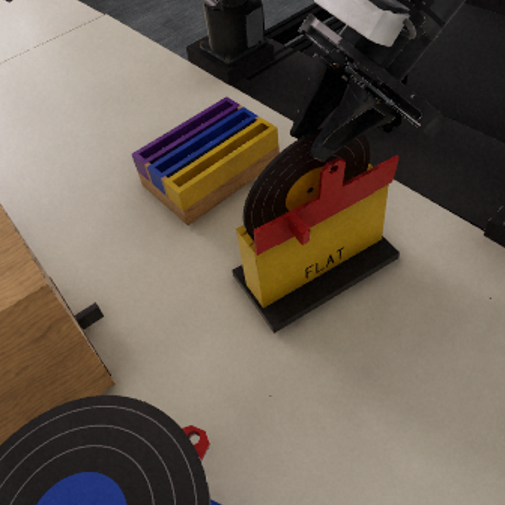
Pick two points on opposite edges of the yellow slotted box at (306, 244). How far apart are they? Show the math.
Actual size ~ 19.5 cm
Edges: (239, 285), (387, 196)
Size in pixels = sqrt((387 - 239)**2 + (285 - 196)**2) = 173 px
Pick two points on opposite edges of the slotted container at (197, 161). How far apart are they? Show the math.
Actual size ~ 18.3 cm
Edges: (152, 195), (261, 118)
Size in pixels = sqrt((261 - 152)**2 + (195 - 118)**2) = 133 px
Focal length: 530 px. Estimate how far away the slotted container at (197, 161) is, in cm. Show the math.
Distance = focal length * actual size / size in pixels = 530 * 18.3 / 133 = 72.9 cm
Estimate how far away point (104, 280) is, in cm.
64.2
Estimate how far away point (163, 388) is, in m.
0.542
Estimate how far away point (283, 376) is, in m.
0.540
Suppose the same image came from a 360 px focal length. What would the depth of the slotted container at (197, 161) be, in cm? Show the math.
Distance = focal length * actual size / size in pixels = 360 * 18.3 / 133 = 49.5 cm
